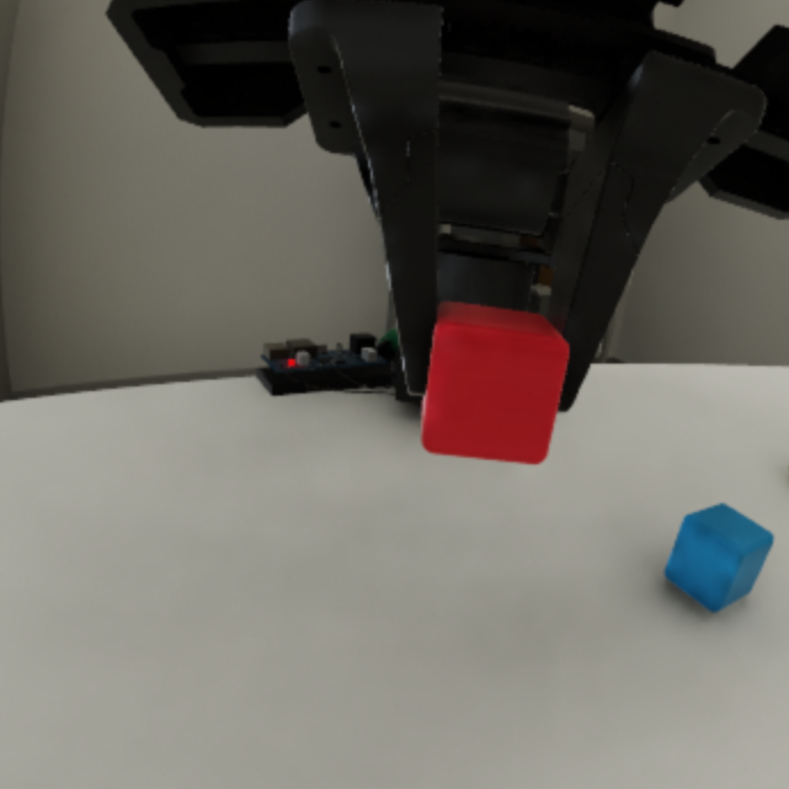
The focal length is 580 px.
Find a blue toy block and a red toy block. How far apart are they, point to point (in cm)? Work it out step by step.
Blue toy block: pixel (700, 559), depth ≈ 17.8 cm
Red toy block: pixel (490, 376), depth ≈ 10.3 cm
Offset across the image ≈ 8.7 cm
Depth offset = 17.8 - 10.3 = 7.5 cm
Straight-line distance = sqrt(offset across the image^2 + depth offset^2) = sqrt(8.7^2 + 7.5^2) = 11.5 cm
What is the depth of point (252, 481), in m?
0.214
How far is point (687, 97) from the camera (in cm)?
9.0
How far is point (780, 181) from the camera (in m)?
0.145
